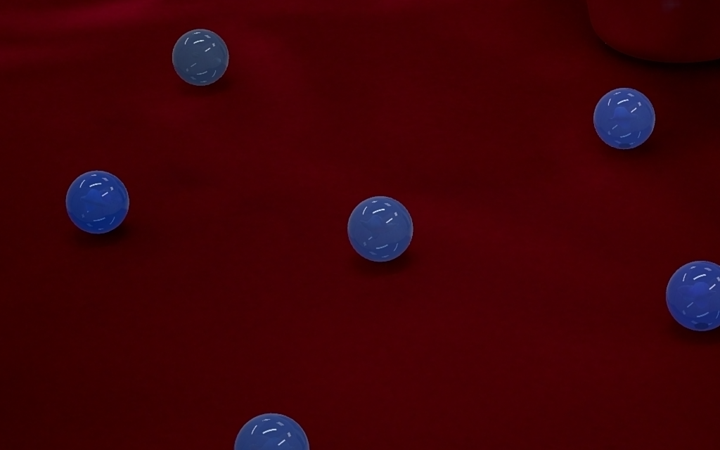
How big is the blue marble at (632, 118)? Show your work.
Actual span ≈ 1.4 cm
Endpoints: (593, 118), (655, 118)
Span in pixels = 655 − 593 = 62 px
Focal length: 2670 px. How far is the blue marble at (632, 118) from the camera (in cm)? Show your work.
Depth = focal length × actual span ÷ span in pixels = 2670 × 1.4 ÷ 62 = 60.3 cm
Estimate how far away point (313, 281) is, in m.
0.550
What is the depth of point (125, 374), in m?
0.521
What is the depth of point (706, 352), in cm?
51.0
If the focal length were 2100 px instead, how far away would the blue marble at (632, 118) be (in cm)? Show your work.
Depth = focal length × actual span ÷ span in pixels = 2100 × 1.4 ÷ 62 = 47.4 cm
